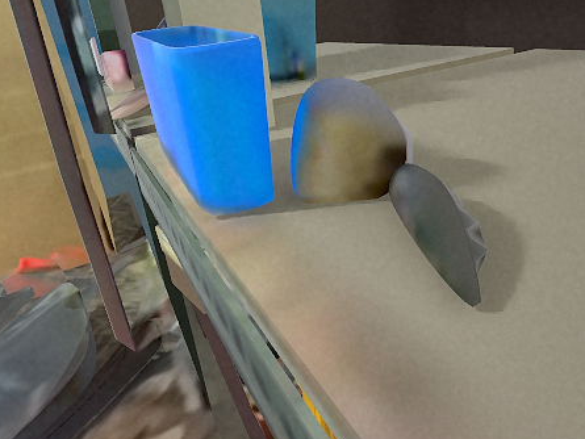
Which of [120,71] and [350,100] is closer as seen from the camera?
[350,100]

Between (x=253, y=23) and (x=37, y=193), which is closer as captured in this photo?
(x=253, y=23)

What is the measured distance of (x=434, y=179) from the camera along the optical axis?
0.146 metres

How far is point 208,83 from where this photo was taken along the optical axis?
0.508ft

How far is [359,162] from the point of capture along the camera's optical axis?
17.4cm

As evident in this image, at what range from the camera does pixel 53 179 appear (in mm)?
653

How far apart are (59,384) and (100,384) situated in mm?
44

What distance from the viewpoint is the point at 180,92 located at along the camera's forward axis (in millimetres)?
159

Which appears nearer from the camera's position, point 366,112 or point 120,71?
point 366,112

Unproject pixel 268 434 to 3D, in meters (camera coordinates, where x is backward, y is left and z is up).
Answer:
(-0.483, 0.025, -0.230)

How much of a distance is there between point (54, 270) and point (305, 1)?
499mm

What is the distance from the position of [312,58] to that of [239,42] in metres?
0.327

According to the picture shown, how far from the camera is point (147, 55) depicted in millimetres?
196

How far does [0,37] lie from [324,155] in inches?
22.68

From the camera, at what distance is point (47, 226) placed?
678mm

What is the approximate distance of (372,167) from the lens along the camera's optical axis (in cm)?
17.5

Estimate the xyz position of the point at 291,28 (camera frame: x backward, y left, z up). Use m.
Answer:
(-0.438, 0.001, 0.188)

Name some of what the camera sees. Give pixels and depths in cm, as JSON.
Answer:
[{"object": "pink box", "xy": [113, 79], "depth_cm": 54.5}, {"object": "grey pouch", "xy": [450, 220], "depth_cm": 13.3}, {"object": "blue bin", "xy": [216, 143], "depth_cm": 16.6}, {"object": "wide dark grey strap", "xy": [126, 369], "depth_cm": 49.7}]
